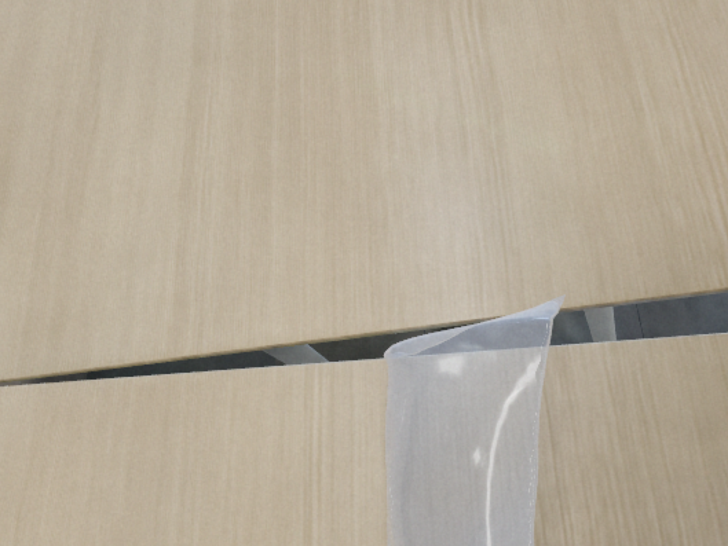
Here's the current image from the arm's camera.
Prompt: Which is farther from the spot the photo was taken from, the surface at (141, 197) or the surface at (113, 15)?
Response: the surface at (113, 15)

Prompt: Which is farther from the spot the photo was taken from, the surface at (487, 256) or the surface at (22, 392)?
Response: the surface at (22, 392)

Prompt: Which is farther from the spot the photo was taken from, the surface at (580, 466) or the surface at (13, 281)?
Response: the surface at (13, 281)

Prompt: How far back from the lens is the surface at (241, 124)?
Response: 15.2 inches

Prompt: What's the 3D distance the surface at (13, 281) to the surface at (22, 392)?
Response: 3.9 inches

Prompt: Compute the norm of the vector from the surface at (113, 15) to the surface at (241, 124).
Response: 8.6 inches

